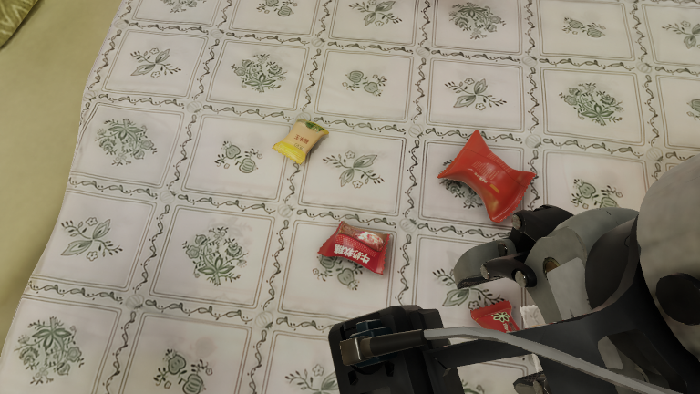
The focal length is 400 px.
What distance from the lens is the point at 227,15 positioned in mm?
407

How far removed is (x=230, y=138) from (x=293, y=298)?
15.3cm

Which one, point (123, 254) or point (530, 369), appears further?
point (123, 254)

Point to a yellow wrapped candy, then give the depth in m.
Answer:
(295, 146), 0.347 m

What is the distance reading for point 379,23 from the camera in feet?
1.312

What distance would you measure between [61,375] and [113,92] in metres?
0.241

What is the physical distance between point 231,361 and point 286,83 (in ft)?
0.790

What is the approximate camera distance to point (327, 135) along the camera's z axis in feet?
1.174

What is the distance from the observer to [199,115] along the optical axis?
0.365m

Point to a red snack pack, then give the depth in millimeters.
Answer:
(504,197), 310 millimeters

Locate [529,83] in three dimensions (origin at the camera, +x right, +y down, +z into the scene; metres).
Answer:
(0.163, -0.103, 0.367)

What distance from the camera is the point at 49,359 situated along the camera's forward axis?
29.4 centimetres

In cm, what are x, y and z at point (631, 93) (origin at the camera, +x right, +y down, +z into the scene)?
(25.1, -9.2, 35.8)

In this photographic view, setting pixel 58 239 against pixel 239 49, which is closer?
pixel 58 239

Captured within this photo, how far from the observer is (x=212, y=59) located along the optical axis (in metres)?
0.385

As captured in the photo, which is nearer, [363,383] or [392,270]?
[363,383]

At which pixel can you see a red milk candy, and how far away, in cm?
(355, 246), 30.5 cm

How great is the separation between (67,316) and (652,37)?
21.99 inches

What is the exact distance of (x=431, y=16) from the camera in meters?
0.400

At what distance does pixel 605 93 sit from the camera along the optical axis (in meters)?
0.360
